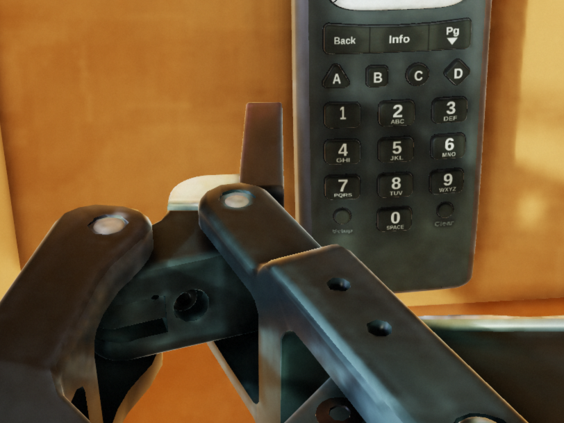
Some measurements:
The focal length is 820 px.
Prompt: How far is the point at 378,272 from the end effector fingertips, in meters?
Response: 0.053 m

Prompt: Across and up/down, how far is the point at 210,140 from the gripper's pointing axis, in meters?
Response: left by 0.051 m, down by 0.020 m

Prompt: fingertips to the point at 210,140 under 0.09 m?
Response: yes

